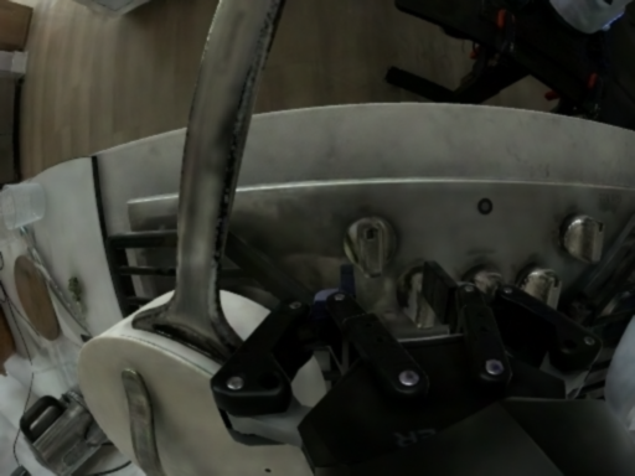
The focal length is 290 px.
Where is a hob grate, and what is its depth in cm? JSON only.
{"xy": [119, 267], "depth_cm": 26.5}
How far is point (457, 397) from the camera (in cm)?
6.6
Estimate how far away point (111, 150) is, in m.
0.285
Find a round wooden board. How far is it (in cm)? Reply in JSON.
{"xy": [27, 285], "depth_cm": 37.4}
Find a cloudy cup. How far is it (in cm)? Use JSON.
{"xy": [17, 208], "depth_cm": 25.6}
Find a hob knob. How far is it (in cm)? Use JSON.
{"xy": [366, 244], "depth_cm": 21.3}
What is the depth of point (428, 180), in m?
0.238
